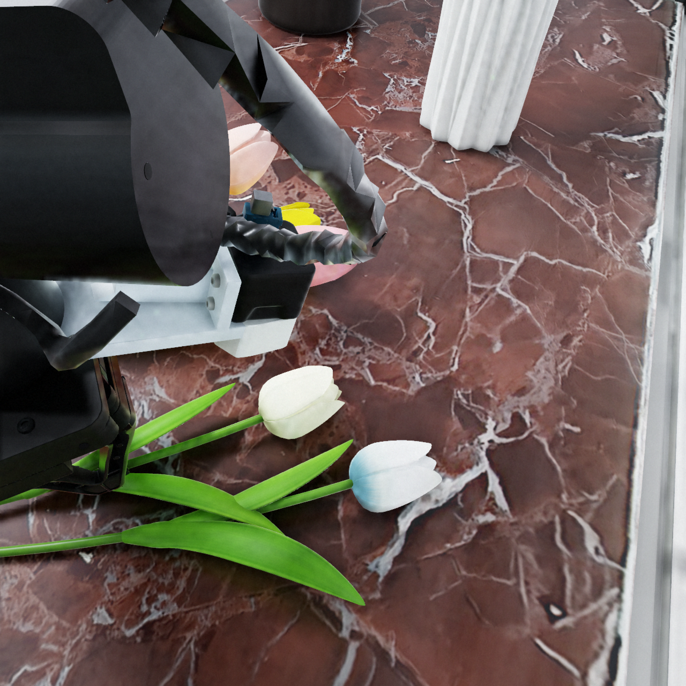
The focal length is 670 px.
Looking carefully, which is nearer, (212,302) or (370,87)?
(212,302)

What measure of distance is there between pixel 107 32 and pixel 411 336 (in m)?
0.302

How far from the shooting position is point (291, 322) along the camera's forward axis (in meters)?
0.266

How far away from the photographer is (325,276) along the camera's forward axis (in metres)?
0.370

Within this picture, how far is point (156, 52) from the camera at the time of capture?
134 mm

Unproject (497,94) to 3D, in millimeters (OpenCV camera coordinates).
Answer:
(112, -181, 487)

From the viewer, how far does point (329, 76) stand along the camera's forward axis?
1.884 ft

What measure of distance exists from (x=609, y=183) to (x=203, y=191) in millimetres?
434

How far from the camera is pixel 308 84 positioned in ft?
1.849

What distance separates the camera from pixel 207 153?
6.45 inches

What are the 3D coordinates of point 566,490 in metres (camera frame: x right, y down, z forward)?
(0.116, 0.076, 0.346)

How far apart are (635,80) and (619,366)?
1.148 ft

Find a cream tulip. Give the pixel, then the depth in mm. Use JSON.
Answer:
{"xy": [295, 390], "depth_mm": 334}

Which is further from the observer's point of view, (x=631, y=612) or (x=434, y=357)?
(x=434, y=357)

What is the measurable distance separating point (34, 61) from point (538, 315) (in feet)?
1.157

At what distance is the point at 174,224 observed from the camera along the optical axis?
0.147 meters

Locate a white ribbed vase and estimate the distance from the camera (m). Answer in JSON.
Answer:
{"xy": [474, 68], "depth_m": 0.474}

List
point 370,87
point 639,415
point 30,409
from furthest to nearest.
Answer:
point 370,87 → point 639,415 → point 30,409

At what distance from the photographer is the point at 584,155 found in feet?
1.755
